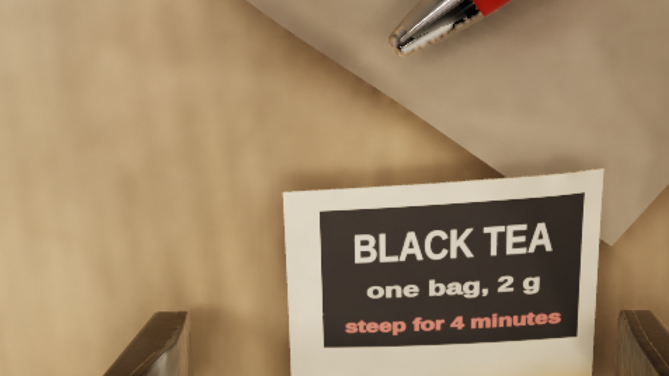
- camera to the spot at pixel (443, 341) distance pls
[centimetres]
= 18.1
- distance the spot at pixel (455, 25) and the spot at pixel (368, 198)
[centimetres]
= 3.6
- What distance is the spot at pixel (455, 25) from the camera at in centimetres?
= 16.1
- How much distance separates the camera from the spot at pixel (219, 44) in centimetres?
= 17.9
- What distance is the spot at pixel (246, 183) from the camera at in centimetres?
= 18.4
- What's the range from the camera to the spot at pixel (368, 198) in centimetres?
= 17.8
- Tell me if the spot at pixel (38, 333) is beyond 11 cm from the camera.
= Yes
